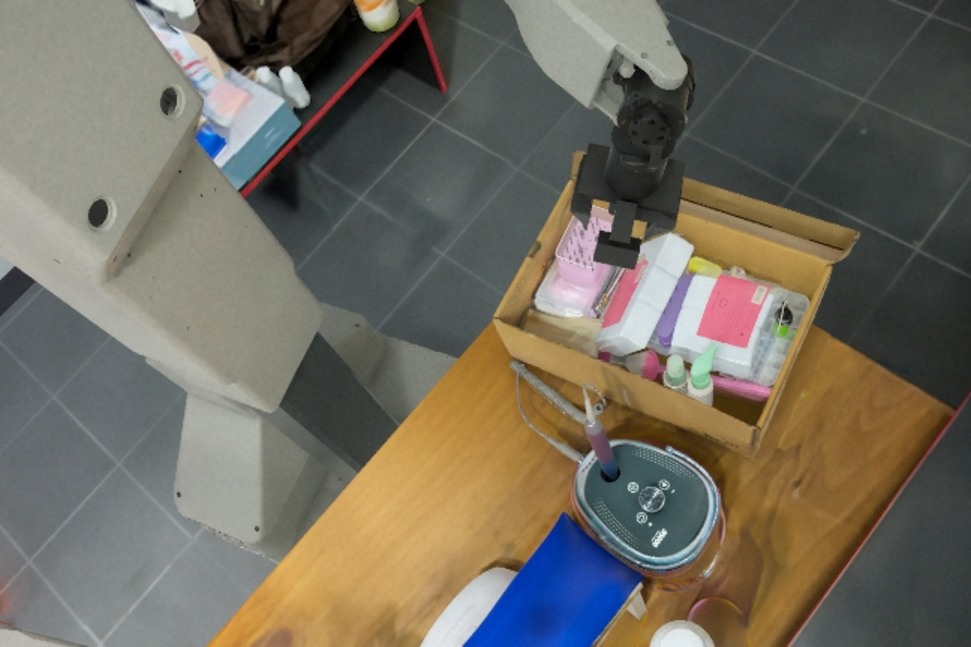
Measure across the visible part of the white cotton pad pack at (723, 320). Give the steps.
True size ≈ 9.8 cm
Edges: (681, 308), (764, 332)
Size in pixels = √((764 − 681)² + (332 − 308)²) = 86 px
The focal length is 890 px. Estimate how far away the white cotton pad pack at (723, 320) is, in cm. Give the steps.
Distance = focal length × true size / size in pixels = 890 × 9.8 / 86 = 101.4 cm
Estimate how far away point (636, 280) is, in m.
1.091
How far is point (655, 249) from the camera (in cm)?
109.6
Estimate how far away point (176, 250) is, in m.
0.935
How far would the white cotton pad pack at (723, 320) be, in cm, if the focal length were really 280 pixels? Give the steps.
Distance = focal length × true size / size in pixels = 280 × 9.8 / 86 = 31.9 cm
